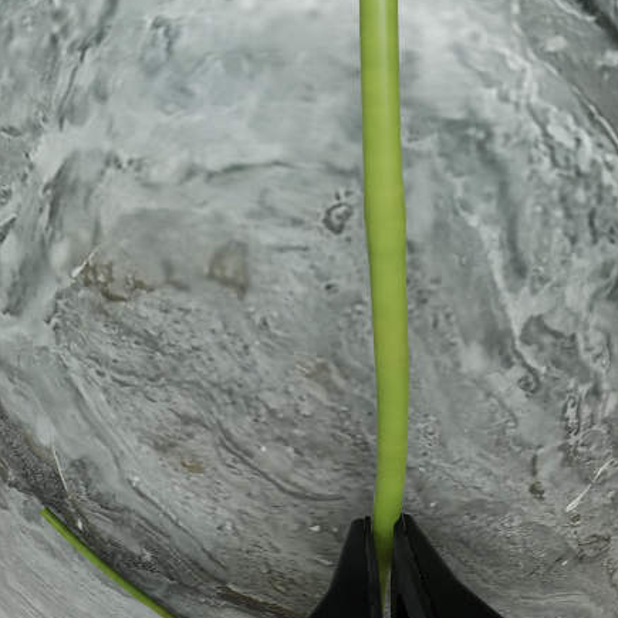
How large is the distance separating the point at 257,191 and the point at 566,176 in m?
0.090

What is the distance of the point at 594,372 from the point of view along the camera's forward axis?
0.121m

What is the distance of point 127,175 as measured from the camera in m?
0.114

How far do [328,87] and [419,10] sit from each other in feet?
0.114

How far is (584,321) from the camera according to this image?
116 millimetres

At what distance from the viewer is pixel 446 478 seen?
0.137m

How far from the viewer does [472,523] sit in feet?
0.471

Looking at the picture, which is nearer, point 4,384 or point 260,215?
point 260,215

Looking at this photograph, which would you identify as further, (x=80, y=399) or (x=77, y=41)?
(x=80, y=399)

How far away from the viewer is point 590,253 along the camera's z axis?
0.360ft

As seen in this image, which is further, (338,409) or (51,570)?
(51,570)

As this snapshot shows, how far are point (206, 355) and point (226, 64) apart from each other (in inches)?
3.39

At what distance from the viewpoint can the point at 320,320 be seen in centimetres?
12.2

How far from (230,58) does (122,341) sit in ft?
0.302

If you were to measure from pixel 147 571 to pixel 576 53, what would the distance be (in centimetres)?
26.7

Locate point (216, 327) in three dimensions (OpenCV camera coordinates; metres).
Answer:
(-0.028, 0.006, 0.126)

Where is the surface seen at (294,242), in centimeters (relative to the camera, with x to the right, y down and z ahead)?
(-0.4, -1.8, 11.6)

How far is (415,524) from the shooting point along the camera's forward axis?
0.086m

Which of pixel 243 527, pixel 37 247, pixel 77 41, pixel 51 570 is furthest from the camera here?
pixel 51 570

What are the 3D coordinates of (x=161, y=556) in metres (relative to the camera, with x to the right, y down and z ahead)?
(-0.069, 0.110, 0.161)

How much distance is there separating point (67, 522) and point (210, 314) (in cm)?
13.6

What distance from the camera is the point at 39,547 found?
17.2 centimetres

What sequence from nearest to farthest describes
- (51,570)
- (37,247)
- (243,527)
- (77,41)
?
1. (77,41)
2. (37,247)
3. (243,527)
4. (51,570)
